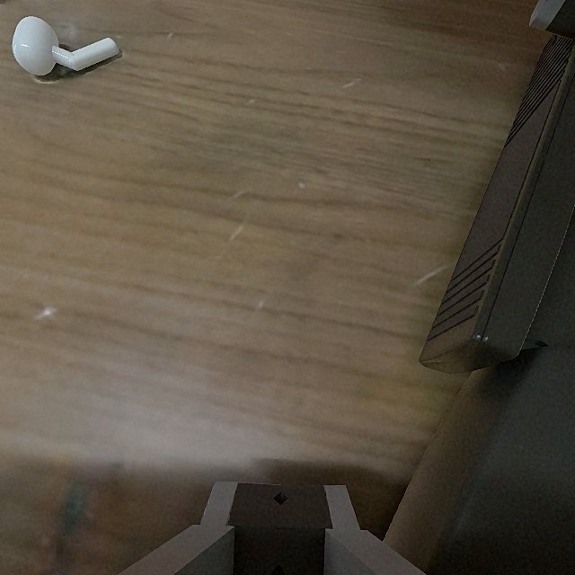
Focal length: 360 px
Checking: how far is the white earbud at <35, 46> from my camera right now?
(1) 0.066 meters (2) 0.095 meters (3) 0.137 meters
3
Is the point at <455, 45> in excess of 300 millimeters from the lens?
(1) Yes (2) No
2
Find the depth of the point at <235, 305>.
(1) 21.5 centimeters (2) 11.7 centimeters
2
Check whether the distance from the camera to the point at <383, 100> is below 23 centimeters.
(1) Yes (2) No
1
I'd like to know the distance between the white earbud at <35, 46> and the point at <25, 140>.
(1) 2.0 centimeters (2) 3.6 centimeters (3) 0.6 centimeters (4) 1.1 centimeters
2
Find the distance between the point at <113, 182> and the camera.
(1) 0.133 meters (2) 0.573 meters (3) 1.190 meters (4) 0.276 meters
1
